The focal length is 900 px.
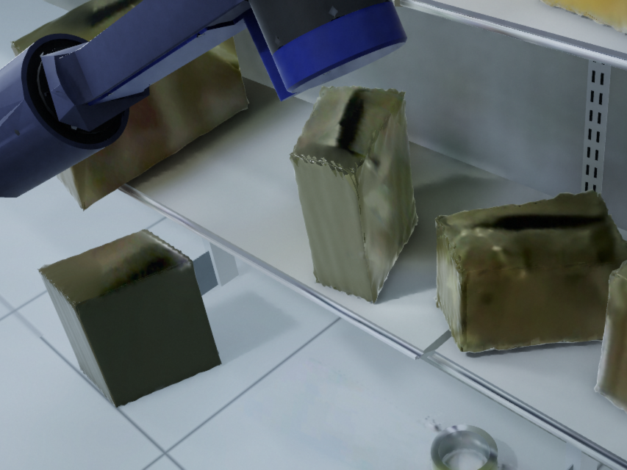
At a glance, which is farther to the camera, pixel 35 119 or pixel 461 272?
pixel 461 272

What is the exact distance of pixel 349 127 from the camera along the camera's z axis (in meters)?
0.967

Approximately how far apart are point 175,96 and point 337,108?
1.240 feet

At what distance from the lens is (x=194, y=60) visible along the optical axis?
1310 mm

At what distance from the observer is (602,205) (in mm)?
897

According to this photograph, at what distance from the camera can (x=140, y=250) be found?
1681 mm

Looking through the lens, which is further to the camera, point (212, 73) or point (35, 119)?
point (212, 73)

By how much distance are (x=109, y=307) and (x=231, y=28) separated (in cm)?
128.6

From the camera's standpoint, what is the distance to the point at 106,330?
5.407 feet

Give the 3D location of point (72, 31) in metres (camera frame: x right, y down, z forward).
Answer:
(-0.338, -0.286, 1.260)

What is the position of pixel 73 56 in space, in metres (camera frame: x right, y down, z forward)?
(-0.118, -0.087, 0.440)

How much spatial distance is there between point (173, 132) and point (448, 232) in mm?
560

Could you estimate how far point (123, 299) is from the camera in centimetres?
162.7

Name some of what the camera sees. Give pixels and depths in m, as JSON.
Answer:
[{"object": "brown box", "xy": [153, 330], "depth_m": 1.693}]

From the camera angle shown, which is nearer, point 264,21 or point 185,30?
point 264,21

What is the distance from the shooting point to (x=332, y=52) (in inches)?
13.48

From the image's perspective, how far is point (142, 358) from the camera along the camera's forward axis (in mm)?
1720

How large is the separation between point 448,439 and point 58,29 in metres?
0.922
